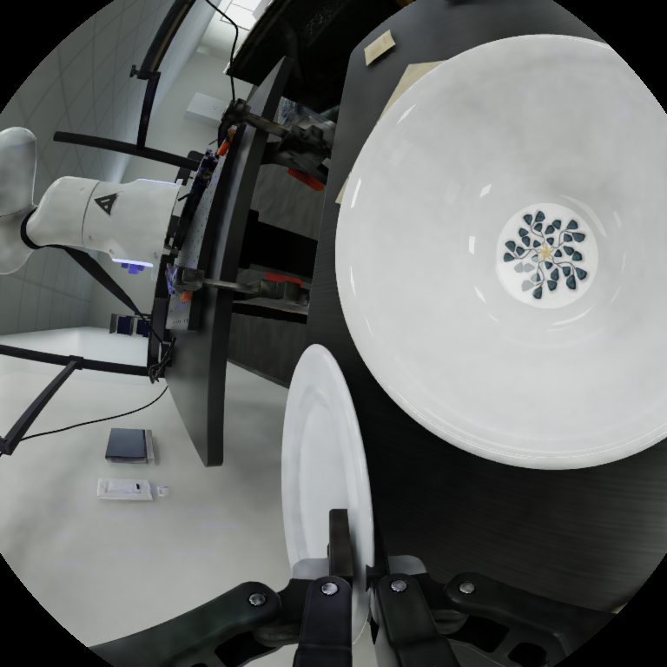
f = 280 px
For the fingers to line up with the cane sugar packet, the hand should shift 4.1 centimeters to the right.
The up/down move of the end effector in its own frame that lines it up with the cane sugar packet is 42.1 centimeters up.
